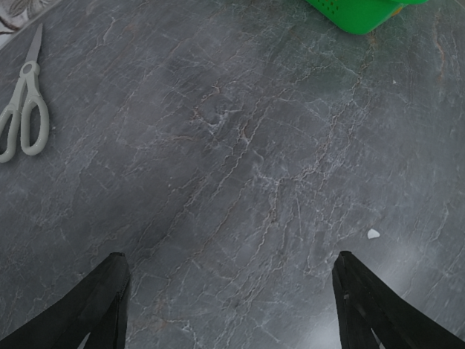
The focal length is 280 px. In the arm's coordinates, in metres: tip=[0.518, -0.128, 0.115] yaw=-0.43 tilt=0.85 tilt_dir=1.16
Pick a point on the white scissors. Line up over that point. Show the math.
White scissors: pixel (22, 108)
Where the gripper would land: (232, 254)
Offset right in the picture ≈ -0.238 m
Offset up in the picture ≈ 0.136 m
Picture right, in the arm's axes = (cos(yaw), sin(yaw)) = (cos(-0.43), sin(-0.43)) = (0.909, -0.417)
Picture up, in the arm's axes = (-sin(yaw), cos(yaw)) = (0.417, 0.909)
Move = offset right · picture right + offset up · picture up = -0.238 · (0.909, -0.417) + 0.136 · (0.417, 0.909) = (-0.160, 0.223) m
Goal = tip + move = (0.518, -0.128) + (-0.160, 0.223) = (0.358, 0.095) m
Distance to move = √((-0.160)² + 0.223²) = 0.274 m
Lined up before moving (within 0.02 m)? 0.274 ≥ 0.02, so no
